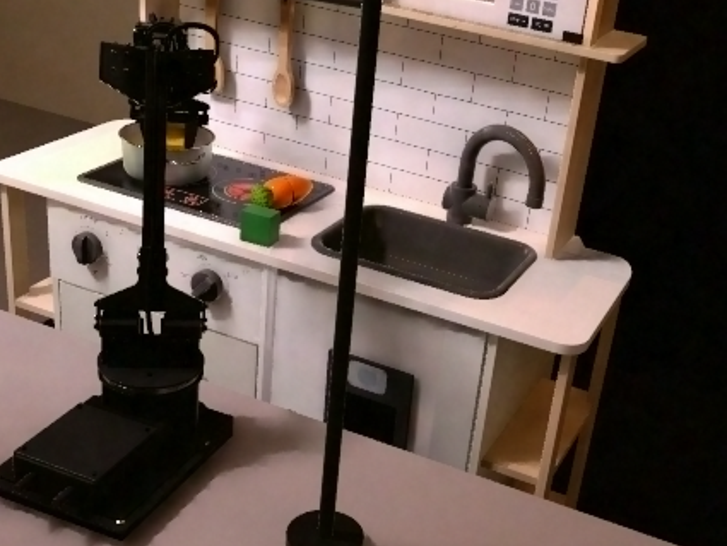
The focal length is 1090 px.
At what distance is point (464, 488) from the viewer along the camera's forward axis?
1073 millimetres

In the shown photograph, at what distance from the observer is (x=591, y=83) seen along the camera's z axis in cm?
125.1

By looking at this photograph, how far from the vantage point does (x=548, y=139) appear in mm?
1338

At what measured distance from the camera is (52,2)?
10.550 feet

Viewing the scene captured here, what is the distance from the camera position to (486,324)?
1153mm

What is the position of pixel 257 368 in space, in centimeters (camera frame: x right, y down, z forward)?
(-12.9, 11.8, 134.1)

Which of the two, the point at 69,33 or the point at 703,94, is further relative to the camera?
the point at 69,33

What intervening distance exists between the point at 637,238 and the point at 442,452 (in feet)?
3.30

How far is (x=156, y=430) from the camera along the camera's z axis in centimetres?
102.2

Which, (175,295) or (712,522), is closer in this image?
(175,295)

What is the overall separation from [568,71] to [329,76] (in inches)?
12.91

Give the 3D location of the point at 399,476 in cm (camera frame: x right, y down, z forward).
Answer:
(3.6, 20.4, 108.2)

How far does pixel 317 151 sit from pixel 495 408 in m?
0.46

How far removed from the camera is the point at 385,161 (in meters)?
1.46

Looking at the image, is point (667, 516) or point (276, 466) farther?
point (667, 516)

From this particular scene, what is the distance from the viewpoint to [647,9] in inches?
78.39

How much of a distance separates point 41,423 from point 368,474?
13.18 inches
